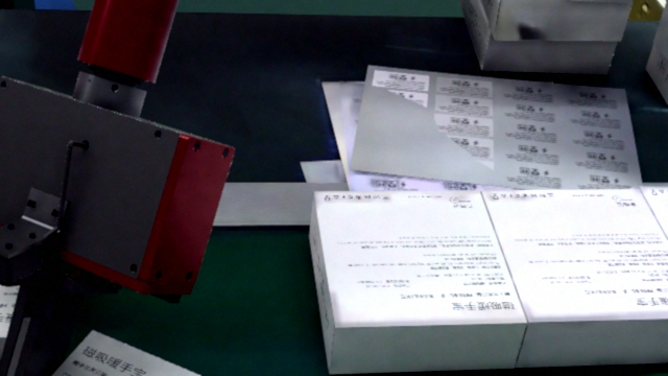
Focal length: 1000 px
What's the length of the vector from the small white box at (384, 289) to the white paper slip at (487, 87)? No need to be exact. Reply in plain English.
As the crow flies, the small white box at (384, 289) to the white paper slip at (487, 87) is 33 centimetres.
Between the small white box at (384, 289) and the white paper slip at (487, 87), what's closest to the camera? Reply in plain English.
Between the small white box at (384, 289) and the white paper slip at (487, 87), the lens is nearest to the small white box.
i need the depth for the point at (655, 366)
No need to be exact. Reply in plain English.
The camera depth at the point at (655, 366) is 66 centimetres.
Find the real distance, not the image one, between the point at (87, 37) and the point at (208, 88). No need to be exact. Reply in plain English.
Between the point at (87, 37) and the point at (208, 88), the distance is 34 centimetres.
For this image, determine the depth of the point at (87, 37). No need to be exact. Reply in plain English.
The depth of the point at (87, 37) is 54 centimetres.
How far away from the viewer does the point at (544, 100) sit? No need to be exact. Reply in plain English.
Relative to the camera, the point at (544, 100) sits at a depth of 90 centimetres.
